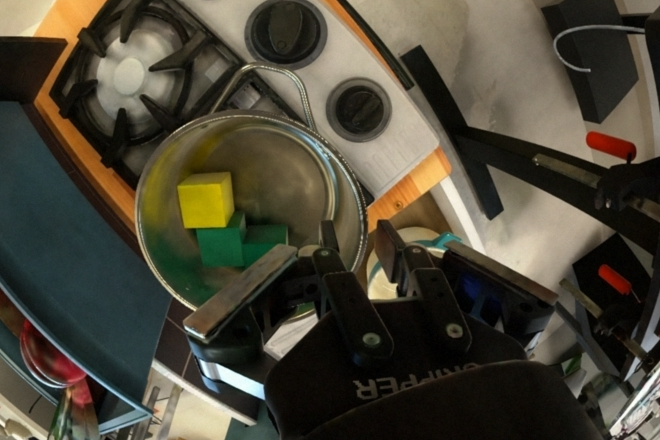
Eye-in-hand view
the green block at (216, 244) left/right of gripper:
Left
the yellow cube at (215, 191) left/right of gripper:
Left
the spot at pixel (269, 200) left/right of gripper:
Left
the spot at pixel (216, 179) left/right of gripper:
Left
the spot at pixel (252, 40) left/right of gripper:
Left
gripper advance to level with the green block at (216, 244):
0.01 metres
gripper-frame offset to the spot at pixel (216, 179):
Left: 0.09 metres; up: 0.03 metres; forward: 0.02 metres
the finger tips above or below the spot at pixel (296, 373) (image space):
Above
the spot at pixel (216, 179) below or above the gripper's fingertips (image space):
Above
